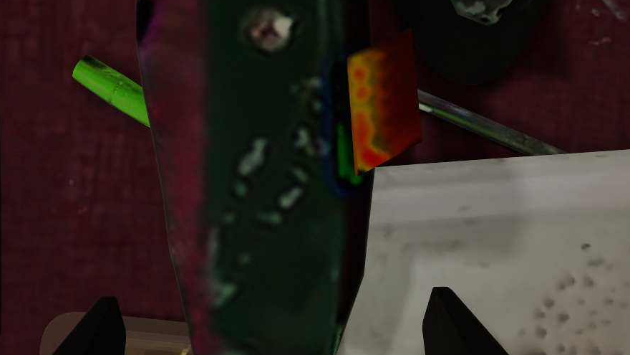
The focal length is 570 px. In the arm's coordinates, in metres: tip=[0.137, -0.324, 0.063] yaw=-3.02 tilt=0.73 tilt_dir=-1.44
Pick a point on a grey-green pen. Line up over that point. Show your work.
Grey-green pen: at (449, 115)
Where the gripper would land: (273, 297)
Gap right in the picture ≈ 0.076 m
Gap up in the picture ≈ 0.056 m
Picture right, in the arm's axes = (cos(yaw), sin(yaw)) = (cos(-3.02), sin(-3.02)) = (-0.993, -0.121)
Picture up, in the arm's axes = (-sin(yaw), cos(yaw)) = (0.121, -0.993)
Move = gap right × picture right + gap up × picture up = 0.076 × (-0.993, -0.121) + 0.056 × (0.121, -0.993) = (-0.069, -0.065) m
Target = tip + move = (0.137, -0.324) + (-0.069, -0.065) = (0.068, -0.389) m
Length of the move = √((-0.069)² + (-0.065)²) = 0.095 m
Lined up before the move (within 0.02 m)? 0.095 ≥ 0.02, so no
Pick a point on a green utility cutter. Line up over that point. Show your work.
Green utility cutter: at (255, 125)
Where the gripper would land: (273, 297)
Gap right in the picture ≈ -0.004 m
Gap up in the picture ≈ 0.038 m
Picture right, in the arm's axes = (cos(yaw), sin(yaw)) = (cos(-3.02), sin(-3.02)) = (-0.993, -0.121)
Picture up, in the arm's axes = (-sin(yaw), cos(yaw)) = (0.121, -0.993)
Move = gap right × picture right + gap up × picture up = -0.004 × (-0.993, -0.121) + 0.038 × (0.121, -0.993) = (0.009, -0.037) m
Target = tip + move = (0.137, -0.324) + (0.009, -0.037) = (0.146, -0.361) m
Length of the move = √(0.009² + (-0.037)²) = 0.038 m
Lined up before the move (within 0.02 m)? 0.038 ≥ 0.02, so no
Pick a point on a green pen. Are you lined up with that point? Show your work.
Green pen: at (109, 87)
Where the gripper would land: (273, 297)
Gap right in the picture ≈ -0.071 m
Gap up in the picture ≈ 0.066 m
Picture right, in the arm's axes = (cos(yaw), sin(yaw)) = (cos(-3.02), sin(-3.02)) = (-0.993, -0.121)
Picture up, in the arm's axes = (-sin(yaw), cos(yaw)) = (0.121, -0.993)
Move = gap right × picture right + gap up × picture up = -0.071 × (-0.993, -0.121) + 0.066 × (0.121, -0.993) = (0.078, -0.057) m
Target = tip + move = (0.137, -0.324) + (0.078, -0.057) = (0.215, -0.381) m
Length of the move = √(0.078² + (-0.057)²) = 0.097 m
Lined up (within 0.02 m)? 0.097 ≥ 0.02, so no
